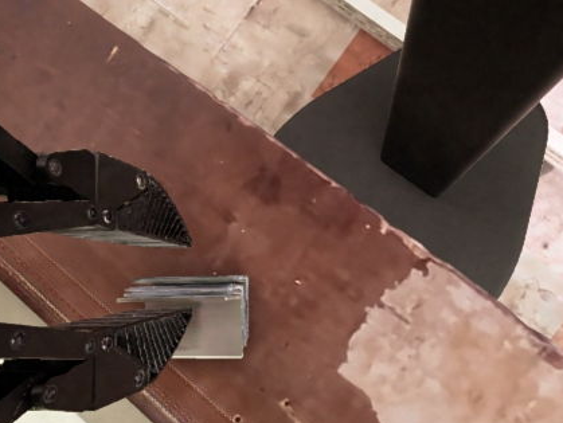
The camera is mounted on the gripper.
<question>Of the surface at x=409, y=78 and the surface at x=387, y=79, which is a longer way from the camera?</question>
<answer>The surface at x=387, y=79.</answer>
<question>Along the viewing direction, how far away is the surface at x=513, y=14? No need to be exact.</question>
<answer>About 28 cm.</answer>
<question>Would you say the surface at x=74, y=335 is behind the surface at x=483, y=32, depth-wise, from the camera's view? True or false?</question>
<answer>False.</answer>
